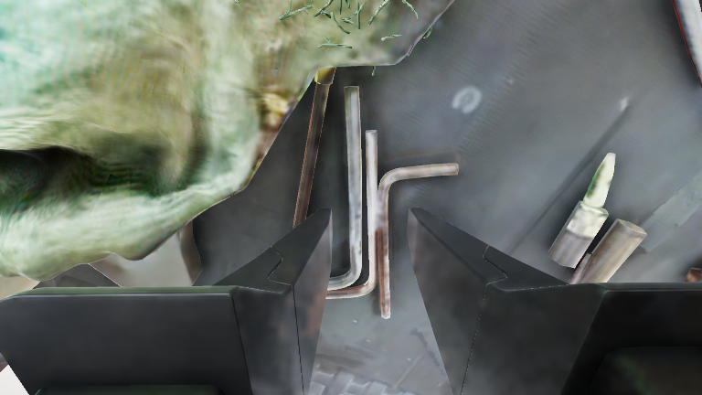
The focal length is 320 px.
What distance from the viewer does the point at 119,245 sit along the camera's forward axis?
6.9 centimetres

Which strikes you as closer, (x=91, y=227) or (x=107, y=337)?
(x=107, y=337)

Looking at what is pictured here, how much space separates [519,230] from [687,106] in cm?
6.2

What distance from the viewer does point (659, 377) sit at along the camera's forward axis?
3.5 centimetres

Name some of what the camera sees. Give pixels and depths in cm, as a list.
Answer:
- short rod (612, 252): 11.3 cm
- thin reddish-brown rod (309, 163): 10.3 cm
- thin hex key (371, 193): 10.8 cm

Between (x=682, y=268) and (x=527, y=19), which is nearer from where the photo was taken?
(x=527, y=19)

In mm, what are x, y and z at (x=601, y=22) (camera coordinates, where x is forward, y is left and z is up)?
(89, -71, 49)

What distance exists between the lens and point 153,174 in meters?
0.075

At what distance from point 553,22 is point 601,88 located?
0.026 meters

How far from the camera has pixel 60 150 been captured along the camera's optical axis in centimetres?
7.3

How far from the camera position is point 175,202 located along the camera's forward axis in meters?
0.073

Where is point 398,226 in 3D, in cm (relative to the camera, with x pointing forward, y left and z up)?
(11.9, -1.8, -1.1)

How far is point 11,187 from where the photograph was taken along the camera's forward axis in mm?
74

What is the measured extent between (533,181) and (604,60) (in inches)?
1.58

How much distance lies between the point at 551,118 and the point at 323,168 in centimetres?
7.6

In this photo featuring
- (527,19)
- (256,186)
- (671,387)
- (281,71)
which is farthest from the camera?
(256,186)

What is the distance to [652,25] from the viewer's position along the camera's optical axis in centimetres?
8.9

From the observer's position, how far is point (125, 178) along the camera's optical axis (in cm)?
7.3
